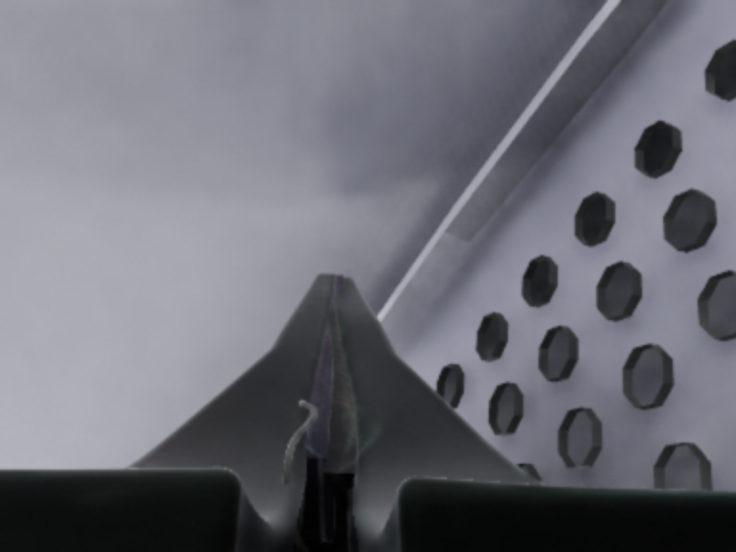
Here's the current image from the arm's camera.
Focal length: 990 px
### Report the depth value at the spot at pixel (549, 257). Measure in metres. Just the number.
0.148

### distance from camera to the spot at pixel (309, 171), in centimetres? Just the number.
16.4

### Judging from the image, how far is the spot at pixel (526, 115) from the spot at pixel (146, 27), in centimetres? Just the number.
5.9

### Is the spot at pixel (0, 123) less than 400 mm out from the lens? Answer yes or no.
Yes.

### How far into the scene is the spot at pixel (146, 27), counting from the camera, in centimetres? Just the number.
15.0

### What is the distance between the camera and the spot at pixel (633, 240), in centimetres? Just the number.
13.0

